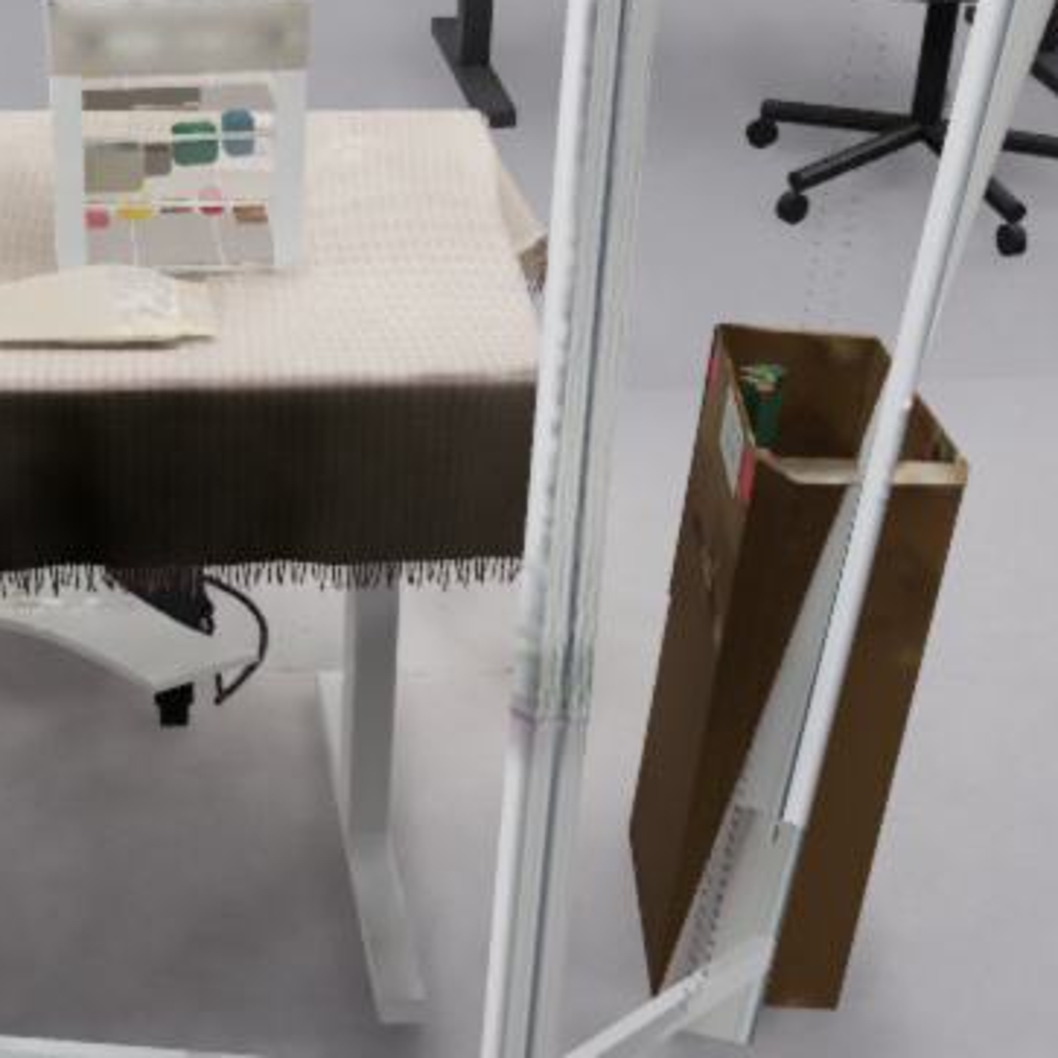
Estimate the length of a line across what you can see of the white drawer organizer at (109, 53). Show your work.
True size: about 21.0 cm
Edge pixels: (52, 125), (306, 125)
Apparent size = 306 - 52 = 254 px
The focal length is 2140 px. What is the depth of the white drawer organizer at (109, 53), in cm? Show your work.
Depth = focal length * true size / apparent size = 2140 * 21.0 / 254 = 176.9 cm
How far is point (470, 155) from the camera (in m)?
2.08
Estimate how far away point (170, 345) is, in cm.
170.9
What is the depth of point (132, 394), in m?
1.67
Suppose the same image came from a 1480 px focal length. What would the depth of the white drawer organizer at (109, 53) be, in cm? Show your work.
Depth = focal length * true size / apparent size = 1480 * 21.0 / 254 = 122.4 cm
